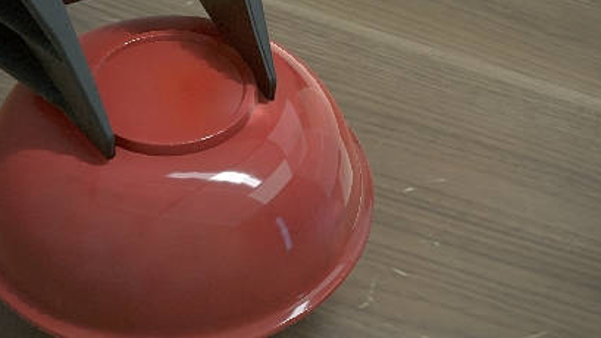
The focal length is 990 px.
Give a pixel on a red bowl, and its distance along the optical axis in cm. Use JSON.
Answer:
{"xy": [78, 229], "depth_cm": 33.4}

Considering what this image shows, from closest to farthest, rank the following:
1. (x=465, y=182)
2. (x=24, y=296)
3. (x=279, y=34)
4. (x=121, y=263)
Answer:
(x=121, y=263), (x=24, y=296), (x=465, y=182), (x=279, y=34)

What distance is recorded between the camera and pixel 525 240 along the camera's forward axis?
46.5 cm

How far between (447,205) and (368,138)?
2.26 inches

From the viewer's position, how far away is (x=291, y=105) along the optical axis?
1.205 ft

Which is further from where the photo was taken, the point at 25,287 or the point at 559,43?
the point at 559,43

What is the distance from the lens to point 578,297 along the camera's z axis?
0.442m

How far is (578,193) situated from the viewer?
19.30 inches

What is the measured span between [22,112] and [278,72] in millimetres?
95

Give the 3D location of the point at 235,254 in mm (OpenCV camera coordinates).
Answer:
(-22, 29, 338)

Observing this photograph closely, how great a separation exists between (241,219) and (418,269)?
0.440 feet

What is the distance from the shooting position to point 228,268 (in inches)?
13.32

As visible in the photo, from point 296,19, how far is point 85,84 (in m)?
0.263

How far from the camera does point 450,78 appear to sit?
21.58 inches

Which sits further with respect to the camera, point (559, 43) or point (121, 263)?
point (559, 43)

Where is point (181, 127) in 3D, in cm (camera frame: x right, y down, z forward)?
(-4.2, -1.5, 34.9)

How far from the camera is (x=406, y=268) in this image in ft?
1.467

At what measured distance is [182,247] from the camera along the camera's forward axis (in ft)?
1.092
